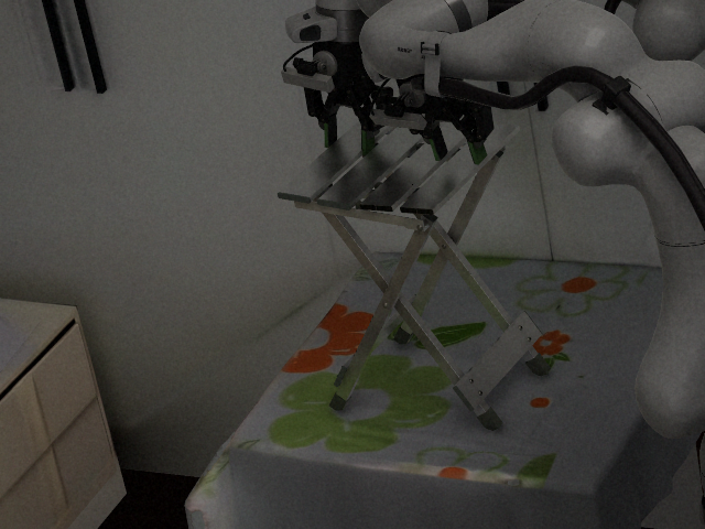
Question: Would you say the spot at pixel (126,122) is behind the silver metal folding stool located at (314,184), depth-wise, from the camera's view? Return a boolean.
Answer: true

Question: Between the spot at pixel (198,135) and the spot at pixel (692,336), which is nearer the lens?
Answer: spot at pixel (692,336)

Question: In this picture, how far from the camera is the spot at pixel (389,12)? (in cm) Digits only.
Answer: 338

